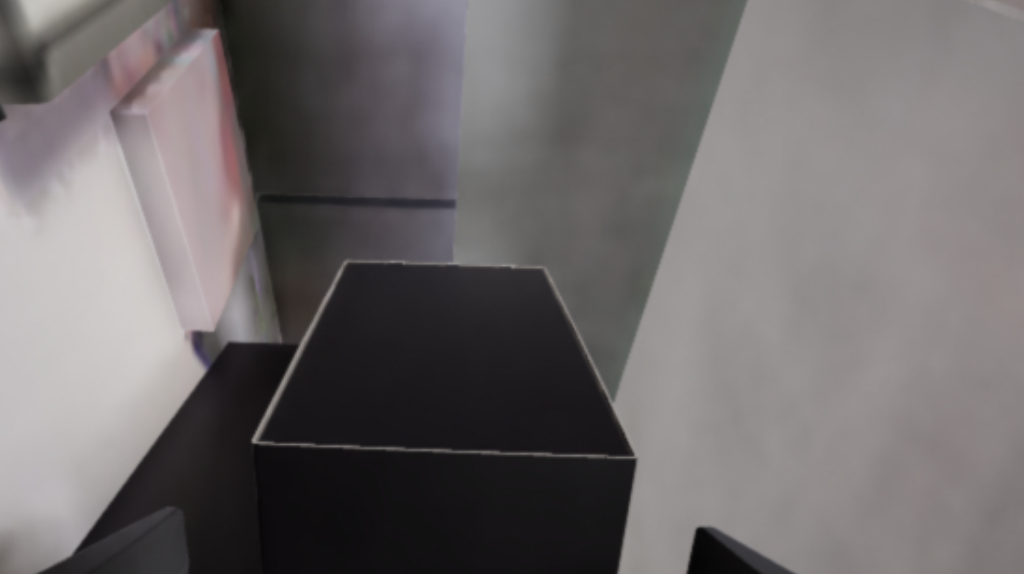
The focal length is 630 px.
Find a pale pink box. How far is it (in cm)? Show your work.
Position in the image: (189, 209)
Edge pixels: (161, 57), (217, 322)
Size in the image = sqrt((217 - 161)**2 + (322 - 57)**2) = 271 px
True size ~ 8.1 cm
Depth = focal length * true size / size in the image = 630 * 8.1 / 271 = 18.8 cm
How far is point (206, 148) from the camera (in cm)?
19.2
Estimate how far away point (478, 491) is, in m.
0.099
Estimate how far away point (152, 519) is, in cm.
10.2
